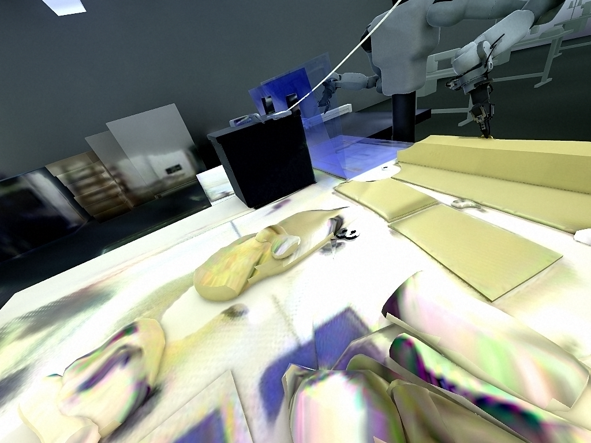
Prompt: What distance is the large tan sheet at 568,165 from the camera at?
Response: 24.2 in

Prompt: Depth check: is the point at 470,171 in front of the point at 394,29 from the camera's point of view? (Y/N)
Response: Y

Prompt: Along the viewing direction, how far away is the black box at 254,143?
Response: 37.6 in

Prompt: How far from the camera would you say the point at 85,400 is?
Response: 16.8 in

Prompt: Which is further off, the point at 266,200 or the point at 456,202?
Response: The point at 266,200

